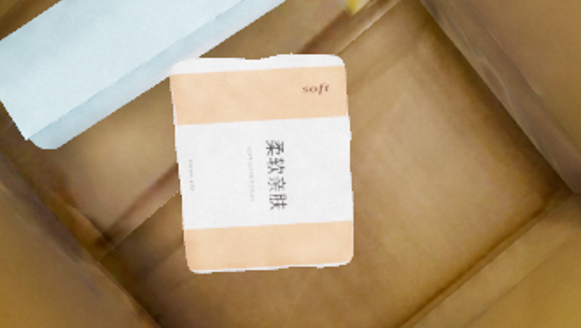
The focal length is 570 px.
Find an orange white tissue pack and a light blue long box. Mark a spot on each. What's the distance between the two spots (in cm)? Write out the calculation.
Orange white tissue pack: at (266, 118), depth ~ 28.6 cm
Light blue long box: at (37, 81), depth ~ 29.2 cm
Gap in the image plane ~ 11.8 cm
Depth gap = 29.2 - 28.6 = 0.6 cm
Distance = sqrt(gap in the image plane**2 + depth gap**2) = sqrt(11.8**2 + 0.6**2) = 11.8 cm
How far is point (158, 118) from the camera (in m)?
0.322
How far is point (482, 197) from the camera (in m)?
0.333
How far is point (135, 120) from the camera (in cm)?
32.3
